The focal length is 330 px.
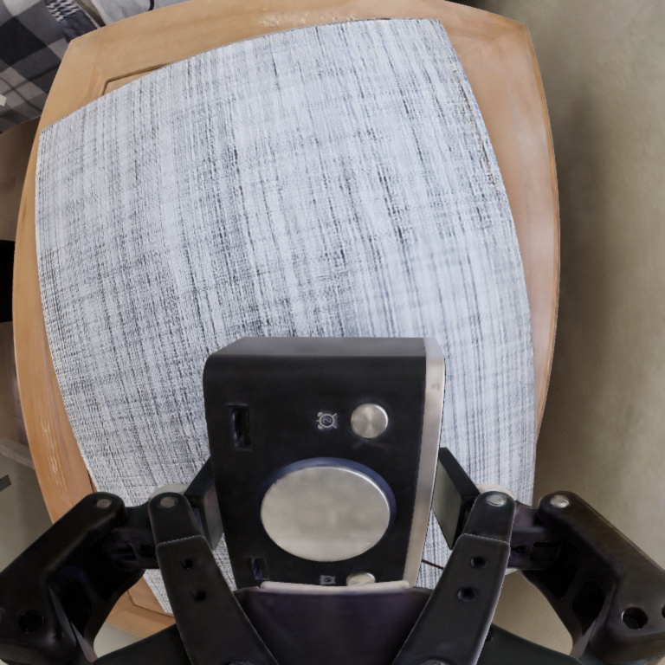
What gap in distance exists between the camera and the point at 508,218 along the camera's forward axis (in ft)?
0.576

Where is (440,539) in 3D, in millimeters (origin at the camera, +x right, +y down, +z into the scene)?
(78, 150, 201)

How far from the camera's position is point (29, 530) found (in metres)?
0.528

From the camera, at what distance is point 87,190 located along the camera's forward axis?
0.175 meters

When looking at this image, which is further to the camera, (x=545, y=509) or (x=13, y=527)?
(x=13, y=527)

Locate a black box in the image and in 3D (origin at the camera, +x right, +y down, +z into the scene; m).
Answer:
(318,495), at (-0.004, 0.047, 0.089)

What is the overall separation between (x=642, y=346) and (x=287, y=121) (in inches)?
11.40

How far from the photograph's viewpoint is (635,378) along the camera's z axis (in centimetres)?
17.6

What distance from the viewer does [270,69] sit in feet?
0.552

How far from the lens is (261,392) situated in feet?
0.293

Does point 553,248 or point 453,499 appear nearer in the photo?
point 453,499

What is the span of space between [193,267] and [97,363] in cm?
9.9

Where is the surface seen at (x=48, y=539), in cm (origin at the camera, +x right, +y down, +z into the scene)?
(-6.6, 4.8, 4.7)

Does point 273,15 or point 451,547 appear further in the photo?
point 273,15

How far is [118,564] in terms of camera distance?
0.210 ft

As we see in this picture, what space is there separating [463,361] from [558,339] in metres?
0.180

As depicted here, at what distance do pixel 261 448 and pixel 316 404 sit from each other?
2.1 cm

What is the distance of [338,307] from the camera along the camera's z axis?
184mm
